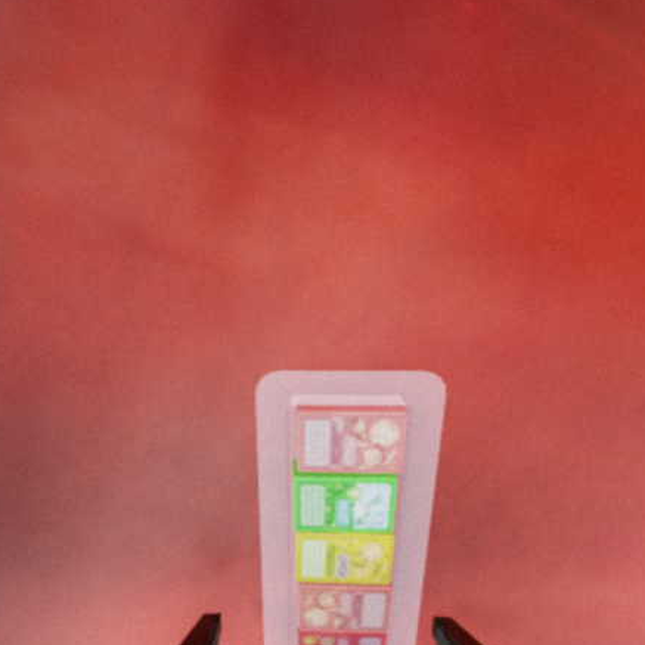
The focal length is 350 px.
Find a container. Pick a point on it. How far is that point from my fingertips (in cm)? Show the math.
Where the fingertips would meet: at (321, 614), depth ≈ 9.6 cm
Container: at (372, 456), depth ≈ 8.2 cm
Forward = object depth − fingertip depth = 8.2 − 9.6 = -1.4 cm
Right of the fingertips ≈ 1.1 cm
Down from the fingertips ≈ -4.9 cm
Total distance = √(forward² + right² + down²) = √((-1.4)² + 1.1² + (-4.9)²) = 5.2 cm
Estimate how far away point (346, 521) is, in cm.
8.7
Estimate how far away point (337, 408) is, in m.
0.081
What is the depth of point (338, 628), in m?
0.097
